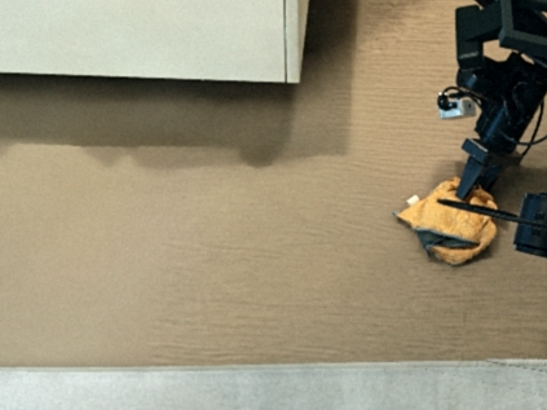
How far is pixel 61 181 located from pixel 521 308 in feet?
2.34

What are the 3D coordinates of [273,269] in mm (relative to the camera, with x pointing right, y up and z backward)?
(0, -92, -2922)

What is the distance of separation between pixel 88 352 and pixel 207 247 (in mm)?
245

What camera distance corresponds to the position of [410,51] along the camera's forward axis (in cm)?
320.2

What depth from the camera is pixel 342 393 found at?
8.851ft

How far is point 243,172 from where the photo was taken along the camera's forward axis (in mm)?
3047

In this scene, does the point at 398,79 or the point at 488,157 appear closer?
the point at 488,157

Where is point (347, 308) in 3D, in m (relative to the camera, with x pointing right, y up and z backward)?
(0.103, -0.145, -2.871)

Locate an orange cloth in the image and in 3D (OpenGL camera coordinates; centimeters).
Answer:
(455, 251), at (25.9, -6.6, -290.6)

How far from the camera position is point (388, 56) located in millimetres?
3196

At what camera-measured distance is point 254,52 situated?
2978mm

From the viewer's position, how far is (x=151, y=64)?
301.6 centimetres

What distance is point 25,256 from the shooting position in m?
2.96

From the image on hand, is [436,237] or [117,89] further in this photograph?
[117,89]

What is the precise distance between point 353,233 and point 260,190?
0.527ft

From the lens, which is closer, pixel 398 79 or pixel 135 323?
pixel 135 323

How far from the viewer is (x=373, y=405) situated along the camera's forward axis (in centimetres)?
268.5

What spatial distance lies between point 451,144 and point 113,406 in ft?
2.23
